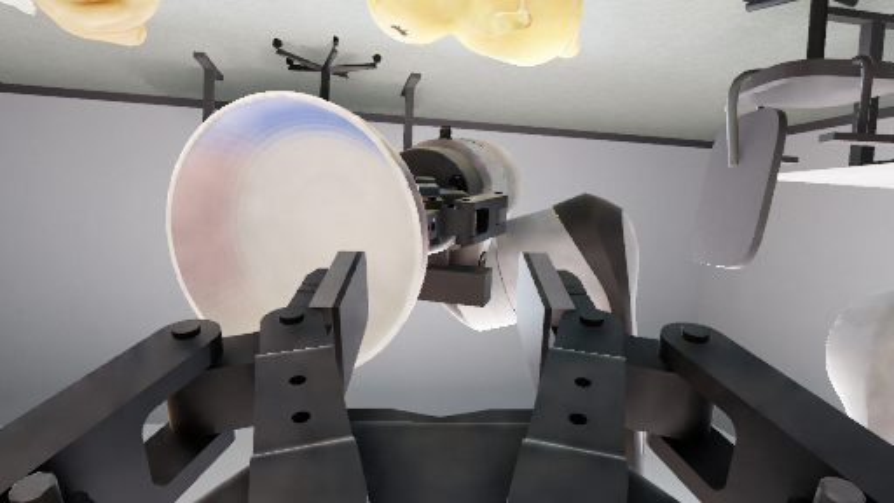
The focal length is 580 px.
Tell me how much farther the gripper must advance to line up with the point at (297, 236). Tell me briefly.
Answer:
Around 0.133 m forward.
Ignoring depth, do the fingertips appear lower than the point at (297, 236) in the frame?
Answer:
Yes.
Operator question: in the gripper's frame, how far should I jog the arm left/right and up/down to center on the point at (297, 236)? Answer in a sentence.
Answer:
The sideways and vertical offset from the gripper's axis to the point at (297, 236) is 0.074 m left and 0.031 m down.
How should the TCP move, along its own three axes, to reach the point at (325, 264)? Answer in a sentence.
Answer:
The gripper should go 0.059 m left, 0.043 m down and 0.127 m forward.
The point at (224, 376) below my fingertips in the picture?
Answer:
Yes.
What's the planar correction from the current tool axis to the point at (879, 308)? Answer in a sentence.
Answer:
Move 0.297 m right and 0.111 m down.
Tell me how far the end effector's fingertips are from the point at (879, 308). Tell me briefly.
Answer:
My estimate: 0.382 m.
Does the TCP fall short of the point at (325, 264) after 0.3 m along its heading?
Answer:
no
